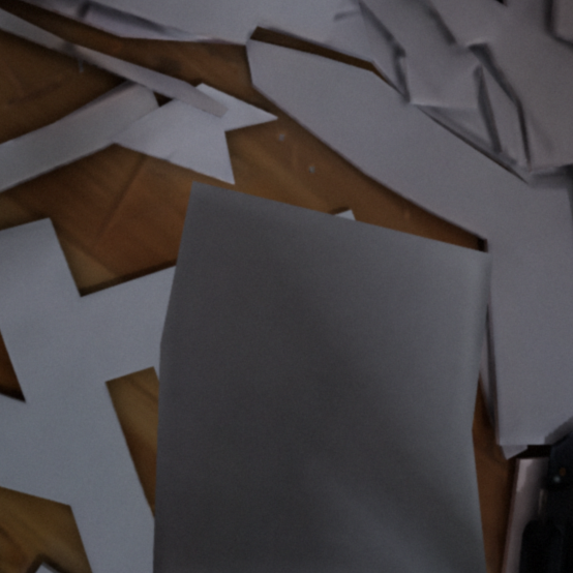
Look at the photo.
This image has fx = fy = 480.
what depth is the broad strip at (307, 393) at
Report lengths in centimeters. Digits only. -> 8.0
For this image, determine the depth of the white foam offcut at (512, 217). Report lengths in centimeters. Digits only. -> 27.3
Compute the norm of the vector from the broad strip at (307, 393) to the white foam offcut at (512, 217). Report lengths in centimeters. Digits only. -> 23.7
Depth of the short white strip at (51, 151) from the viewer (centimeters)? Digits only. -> 23.0
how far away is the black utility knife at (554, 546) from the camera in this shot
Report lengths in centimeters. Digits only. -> 24.1
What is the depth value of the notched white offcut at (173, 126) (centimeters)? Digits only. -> 24.2
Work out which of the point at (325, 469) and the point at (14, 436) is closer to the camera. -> point at (325, 469)
